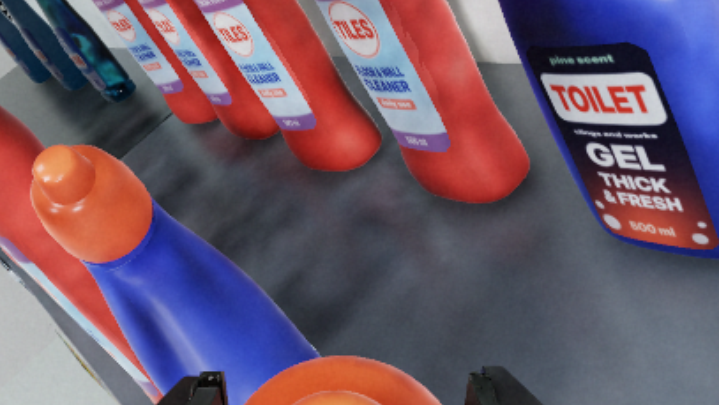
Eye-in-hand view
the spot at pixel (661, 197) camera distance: 0.347 m.
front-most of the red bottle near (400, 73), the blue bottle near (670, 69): The blue bottle.
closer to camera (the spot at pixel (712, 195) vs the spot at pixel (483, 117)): The spot at pixel (712, 195).
